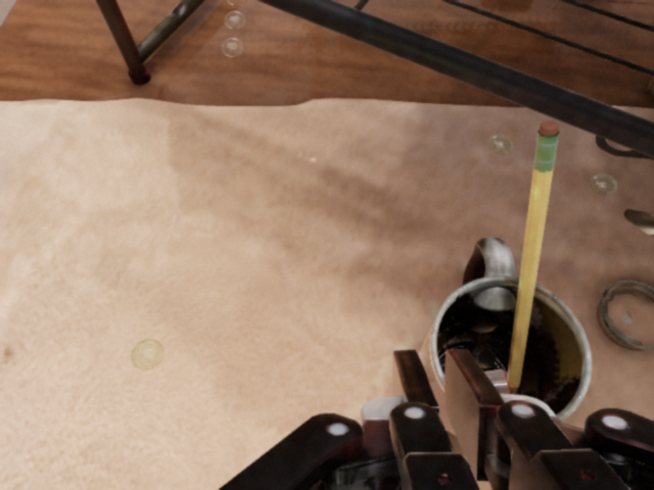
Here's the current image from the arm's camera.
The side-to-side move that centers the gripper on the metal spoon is 19 cm to the right.
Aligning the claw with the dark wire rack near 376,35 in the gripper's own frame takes 1 cm to the left and 13 cm up.
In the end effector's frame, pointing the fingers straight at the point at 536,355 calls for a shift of 9 cm to the right and 4 cm down.
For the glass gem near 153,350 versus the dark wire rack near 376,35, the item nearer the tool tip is the dark wire rack.
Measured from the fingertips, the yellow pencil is 13 cm away.
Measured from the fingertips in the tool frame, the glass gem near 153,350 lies 14 cm to the left, 5 cm down and 16 cm forward.
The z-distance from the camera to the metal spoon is 37 cm.
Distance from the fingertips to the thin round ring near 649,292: 25 cm.
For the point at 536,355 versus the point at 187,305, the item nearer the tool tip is the point at 536,355.
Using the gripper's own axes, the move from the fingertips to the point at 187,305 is 12 cm to the left, 3 cm down and 18 cm forward.
